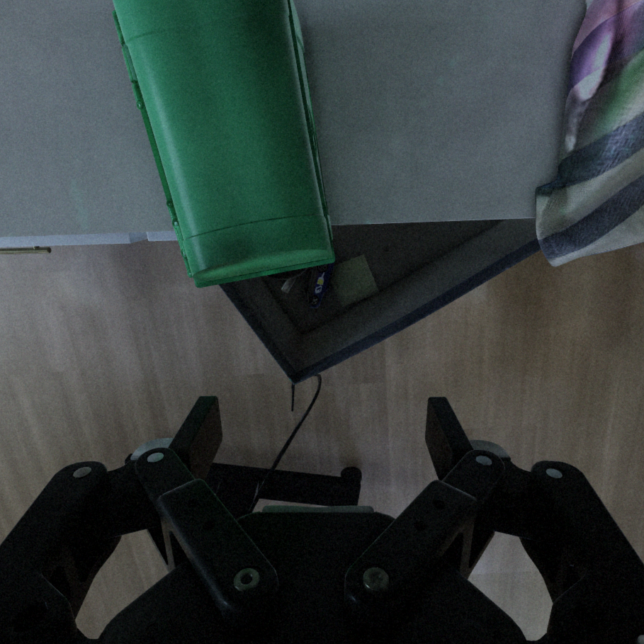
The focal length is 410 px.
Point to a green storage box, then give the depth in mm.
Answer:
(261,181), 184 mm

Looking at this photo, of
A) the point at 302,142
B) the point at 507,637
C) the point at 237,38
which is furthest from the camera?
the point at 302,142

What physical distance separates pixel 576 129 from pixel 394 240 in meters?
0.247

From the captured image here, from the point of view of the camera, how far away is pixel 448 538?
0.307ft

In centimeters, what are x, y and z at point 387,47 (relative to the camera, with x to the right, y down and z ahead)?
(3.9, -16.5, 24.9)

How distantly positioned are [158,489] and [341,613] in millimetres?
59

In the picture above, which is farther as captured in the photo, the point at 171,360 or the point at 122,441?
the point at 122,441

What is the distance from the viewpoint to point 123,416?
3.395ft

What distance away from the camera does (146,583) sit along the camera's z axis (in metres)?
1.206

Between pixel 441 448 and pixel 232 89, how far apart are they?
16.5 centimetres

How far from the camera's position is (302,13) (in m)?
0.245

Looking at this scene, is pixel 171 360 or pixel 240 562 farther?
pixel 171 360

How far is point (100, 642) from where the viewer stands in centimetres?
7.9

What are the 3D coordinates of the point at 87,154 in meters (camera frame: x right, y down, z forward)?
(-0.152, -0.109, 0.273)

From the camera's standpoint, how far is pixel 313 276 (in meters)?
0.485

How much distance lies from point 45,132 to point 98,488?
25.4cm

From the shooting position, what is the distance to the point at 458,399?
0.993 m

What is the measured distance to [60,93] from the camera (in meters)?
0.262
